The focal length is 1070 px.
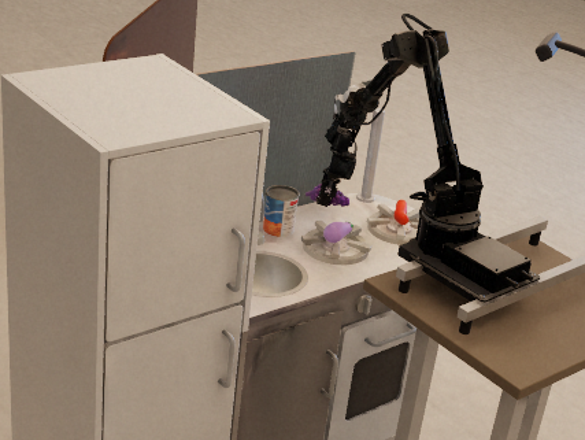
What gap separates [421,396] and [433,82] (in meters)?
0.517

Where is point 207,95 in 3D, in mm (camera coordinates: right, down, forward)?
(-134, -197, 1718)

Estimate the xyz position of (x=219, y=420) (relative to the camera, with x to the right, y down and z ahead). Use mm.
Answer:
(-129, 354, 1891)

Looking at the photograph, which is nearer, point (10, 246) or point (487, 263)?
point (487, 263)

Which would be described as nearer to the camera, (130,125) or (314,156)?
(130,125)

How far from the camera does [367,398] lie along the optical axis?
2.173m

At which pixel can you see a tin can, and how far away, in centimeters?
[285,217], 209.3 centimeters

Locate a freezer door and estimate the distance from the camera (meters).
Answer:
[166,261], 1.648 meters

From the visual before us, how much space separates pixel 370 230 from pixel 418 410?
499 millimetres

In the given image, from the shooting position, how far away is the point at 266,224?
6.933ft

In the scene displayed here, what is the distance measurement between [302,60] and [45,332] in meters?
0.736

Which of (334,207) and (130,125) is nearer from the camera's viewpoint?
(130,125)

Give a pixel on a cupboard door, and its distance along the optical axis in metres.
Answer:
[306,359], 1.981 metres

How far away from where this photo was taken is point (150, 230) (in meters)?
1.602

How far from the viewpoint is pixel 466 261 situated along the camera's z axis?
1.705 m

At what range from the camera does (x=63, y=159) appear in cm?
158.3

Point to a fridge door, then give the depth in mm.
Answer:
(156, 389), 1758 mm

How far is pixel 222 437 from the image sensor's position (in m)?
1.917

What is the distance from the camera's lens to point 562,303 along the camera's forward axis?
1.786 meters

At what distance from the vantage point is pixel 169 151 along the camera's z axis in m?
1.559

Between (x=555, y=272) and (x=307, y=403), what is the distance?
1.834 feet
